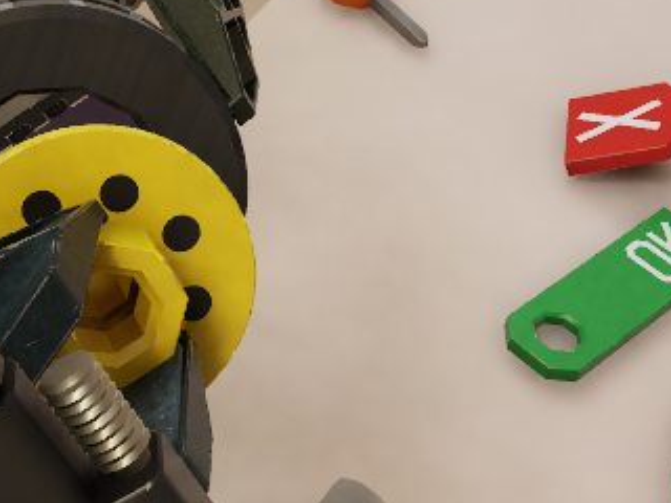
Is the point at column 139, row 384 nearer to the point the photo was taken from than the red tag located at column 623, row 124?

Yep

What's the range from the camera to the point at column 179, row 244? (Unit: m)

0.238 m, roughly.

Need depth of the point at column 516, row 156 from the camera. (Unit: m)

Roughly 0.498 m.

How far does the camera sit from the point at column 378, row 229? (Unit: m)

Depth: 0.462 m.

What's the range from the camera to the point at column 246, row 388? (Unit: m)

That's 0.410 m.

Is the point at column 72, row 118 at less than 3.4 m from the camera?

Yep

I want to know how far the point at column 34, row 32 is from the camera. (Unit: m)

Around 0.268 m.

